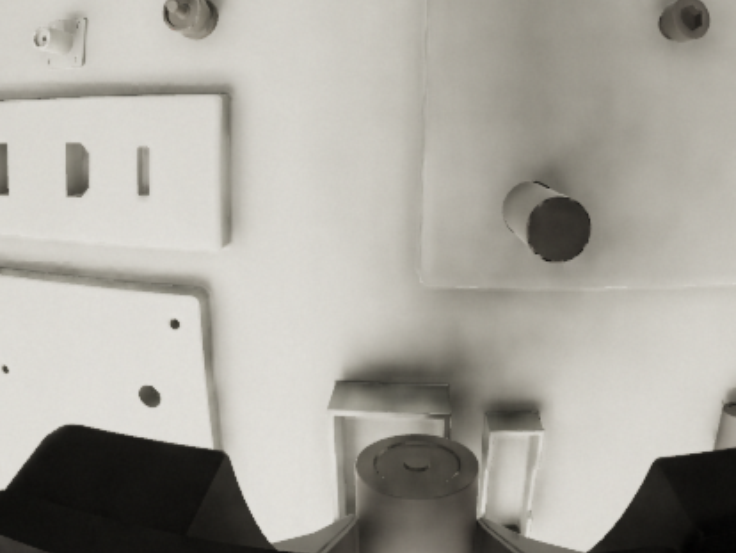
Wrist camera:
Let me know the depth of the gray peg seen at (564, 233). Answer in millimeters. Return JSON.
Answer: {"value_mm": 126}
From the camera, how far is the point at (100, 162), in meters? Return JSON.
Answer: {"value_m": 0.174}
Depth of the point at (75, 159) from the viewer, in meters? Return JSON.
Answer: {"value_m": 0.181}
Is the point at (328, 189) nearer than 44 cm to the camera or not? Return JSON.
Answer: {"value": true}
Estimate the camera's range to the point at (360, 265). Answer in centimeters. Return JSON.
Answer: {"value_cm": 18.3}
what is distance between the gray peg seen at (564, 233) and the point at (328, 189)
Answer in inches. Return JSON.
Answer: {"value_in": 3.1}
